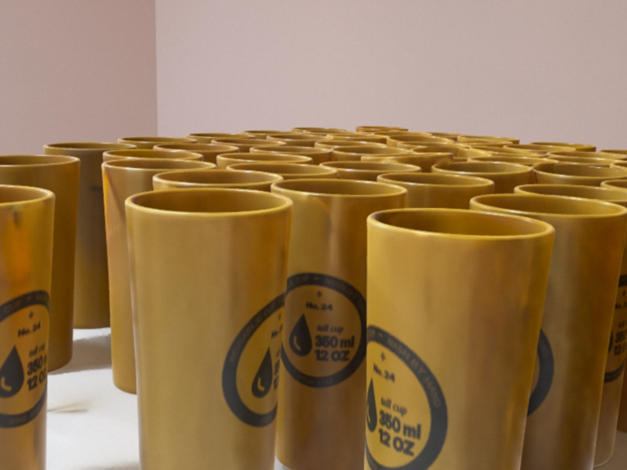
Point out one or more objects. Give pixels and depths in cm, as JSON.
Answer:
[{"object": "gold cup", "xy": [225, 261], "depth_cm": 27.2}]

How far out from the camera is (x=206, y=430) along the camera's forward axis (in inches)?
11.22

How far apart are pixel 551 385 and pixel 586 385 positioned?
0.053ft

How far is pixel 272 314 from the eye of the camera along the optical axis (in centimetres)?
29.1

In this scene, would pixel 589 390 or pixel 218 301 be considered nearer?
pixel 218 301

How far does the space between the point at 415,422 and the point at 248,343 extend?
2.89 inches

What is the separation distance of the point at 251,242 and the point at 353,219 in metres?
0.065

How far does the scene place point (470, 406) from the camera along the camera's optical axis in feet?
0.789

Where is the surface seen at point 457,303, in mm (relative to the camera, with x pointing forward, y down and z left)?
(233, 22, -46)

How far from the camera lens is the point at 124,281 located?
429 mm

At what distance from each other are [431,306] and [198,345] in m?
0.092

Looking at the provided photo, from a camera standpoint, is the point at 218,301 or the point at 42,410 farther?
the point at 42,410

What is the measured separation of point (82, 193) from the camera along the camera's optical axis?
534 mm

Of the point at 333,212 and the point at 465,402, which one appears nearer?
the point at 465,402

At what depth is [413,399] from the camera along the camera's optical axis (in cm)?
24.5

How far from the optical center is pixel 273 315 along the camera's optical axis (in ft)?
0.956

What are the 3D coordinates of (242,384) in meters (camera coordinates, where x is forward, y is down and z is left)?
(0.286, 0.058, 0.027)

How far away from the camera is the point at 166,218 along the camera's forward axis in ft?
0.882
